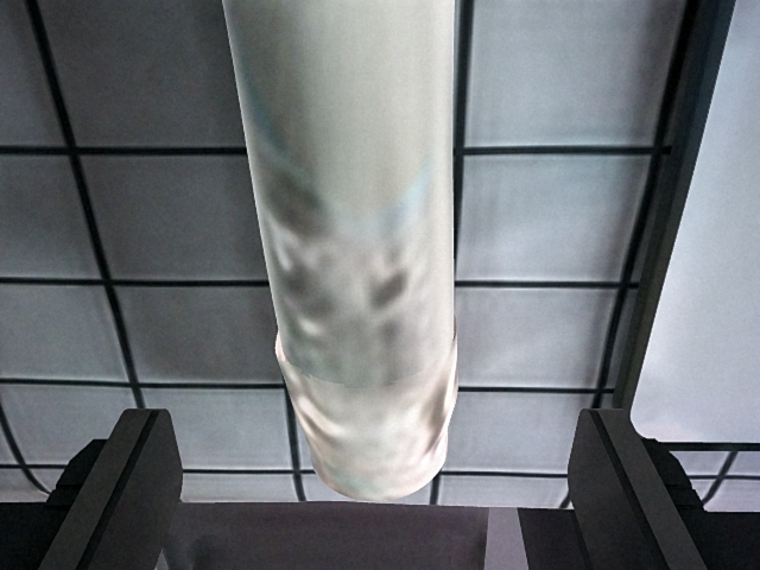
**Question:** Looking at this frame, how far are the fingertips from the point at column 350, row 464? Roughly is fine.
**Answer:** Approximately 3 centimeters.

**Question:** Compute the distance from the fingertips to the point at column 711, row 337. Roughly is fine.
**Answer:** Approximately 10 centimeters.

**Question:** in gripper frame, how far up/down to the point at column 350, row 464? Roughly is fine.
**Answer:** Down: 3 centimeters.

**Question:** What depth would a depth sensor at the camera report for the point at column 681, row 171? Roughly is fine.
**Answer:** Approximately 14 centimeters.

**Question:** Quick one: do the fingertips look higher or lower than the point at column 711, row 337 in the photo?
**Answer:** Lower.

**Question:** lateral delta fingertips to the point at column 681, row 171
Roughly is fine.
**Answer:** Right: 7 centimeters.

